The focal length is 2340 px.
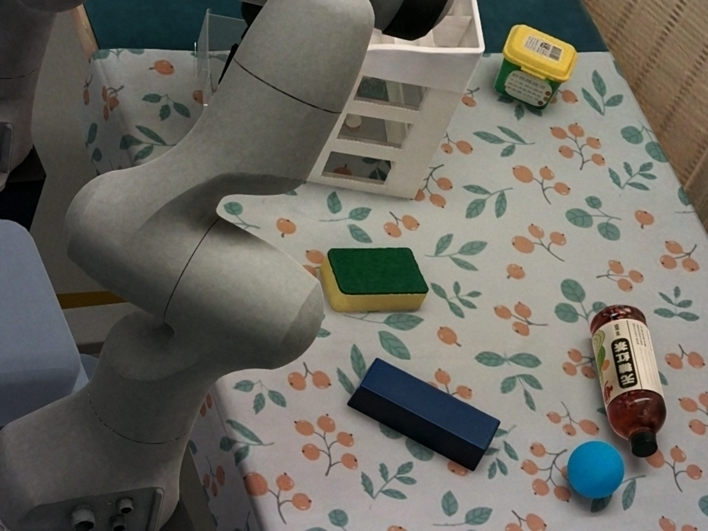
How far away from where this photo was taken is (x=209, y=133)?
6.862ft

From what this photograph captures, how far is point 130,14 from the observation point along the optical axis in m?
2.886

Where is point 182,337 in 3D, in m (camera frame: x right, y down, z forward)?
(-0.158, 0.066, 2.144)

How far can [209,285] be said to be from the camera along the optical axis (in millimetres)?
2101

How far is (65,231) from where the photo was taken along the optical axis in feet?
7.022

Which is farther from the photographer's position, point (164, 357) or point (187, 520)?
point (187, 520)

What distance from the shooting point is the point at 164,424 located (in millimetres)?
2236

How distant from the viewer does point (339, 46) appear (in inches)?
81.23

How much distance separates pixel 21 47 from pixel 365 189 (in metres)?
0.494

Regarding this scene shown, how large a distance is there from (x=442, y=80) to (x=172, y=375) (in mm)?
648

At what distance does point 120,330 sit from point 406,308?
54.1 cm

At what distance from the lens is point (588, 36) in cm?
314.3

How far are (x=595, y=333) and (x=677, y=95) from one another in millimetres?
741

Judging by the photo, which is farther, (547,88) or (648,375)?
(547,88)

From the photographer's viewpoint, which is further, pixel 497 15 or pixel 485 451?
pixel 497 15

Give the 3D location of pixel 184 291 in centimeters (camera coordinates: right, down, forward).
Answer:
(-15.3, 2.3, 210.6)

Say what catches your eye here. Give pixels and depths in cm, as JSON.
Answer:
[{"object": "green container", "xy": [516, 87], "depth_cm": 298.2}, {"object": "brown tea bottle", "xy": [612, 323], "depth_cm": 269.2}, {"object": "blue ball", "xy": [586, 466], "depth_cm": 253.9}, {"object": "blue box", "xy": [377, 388], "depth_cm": 254.1}]

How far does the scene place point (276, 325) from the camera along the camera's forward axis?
6.897 ft
